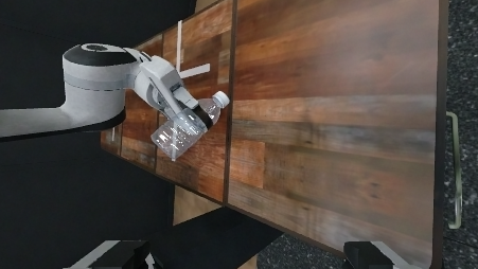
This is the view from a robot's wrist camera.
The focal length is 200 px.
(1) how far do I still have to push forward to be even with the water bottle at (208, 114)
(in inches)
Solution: 11.5
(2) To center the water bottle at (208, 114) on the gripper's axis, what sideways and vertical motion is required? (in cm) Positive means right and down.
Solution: -8.0, -8.2
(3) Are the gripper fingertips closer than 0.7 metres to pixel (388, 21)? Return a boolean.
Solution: True
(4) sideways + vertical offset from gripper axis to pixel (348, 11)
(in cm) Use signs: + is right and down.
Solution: +17.4, -26.8
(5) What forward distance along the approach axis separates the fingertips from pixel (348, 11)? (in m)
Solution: 0.243
